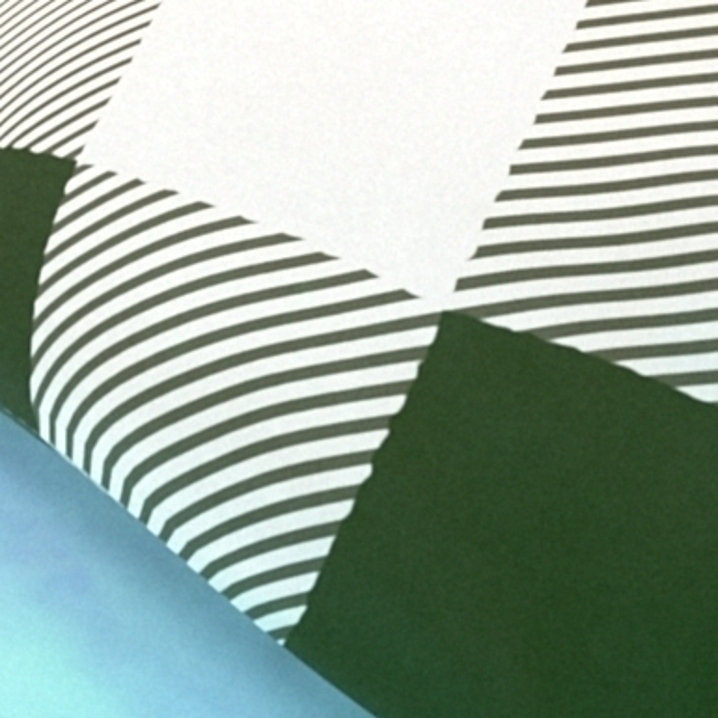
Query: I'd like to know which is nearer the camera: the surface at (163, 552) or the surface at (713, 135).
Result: the surface at (713, 135)
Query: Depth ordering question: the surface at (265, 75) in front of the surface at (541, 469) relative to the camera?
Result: no
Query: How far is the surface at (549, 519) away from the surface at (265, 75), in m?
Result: around 0.086m
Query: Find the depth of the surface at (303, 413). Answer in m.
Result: around 0.123m
